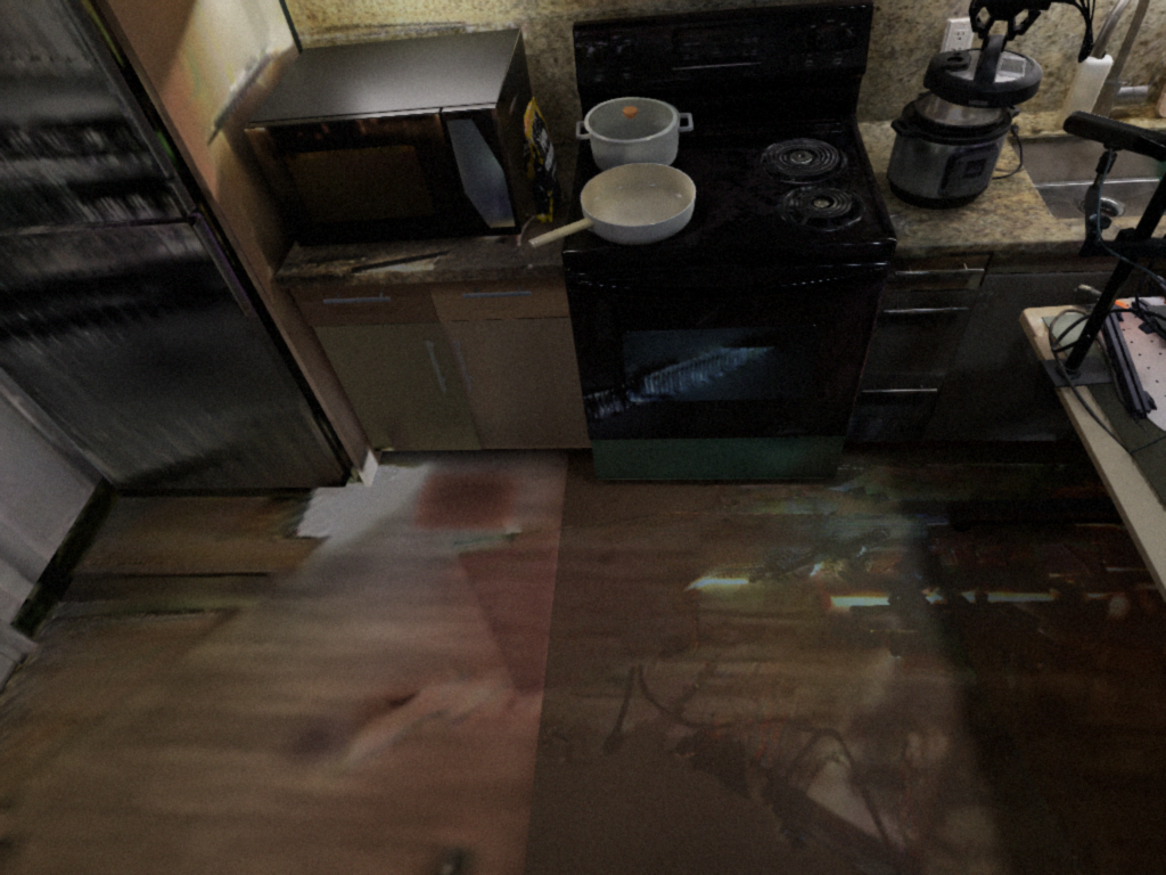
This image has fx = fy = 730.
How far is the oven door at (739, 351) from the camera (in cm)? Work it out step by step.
Physical size ≈ 75.5 cm
Edge pixels: (576, 358), (869, 346)
Size in pixels = √((869 − 576)² + (358 − 346)²) = 293 px
Depth = focal length × physical size ÷ size in pixels = 730 × 75.5 ÷ 293 = 188.1 cm
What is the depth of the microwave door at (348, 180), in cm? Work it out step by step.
Physical size ≈ 48.0 cm
Edge pixels: (271, 187), (456, 172)
Size in pixels = √((456 − 271)² + (187 − 172)²) = 186 px
Depth = focal length × physical size ÷ size in pixels = 730 × 48.0 ÷ 186 = 188.4 cm
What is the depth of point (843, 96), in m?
1.968
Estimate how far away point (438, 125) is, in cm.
166.3
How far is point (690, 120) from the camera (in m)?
1.862
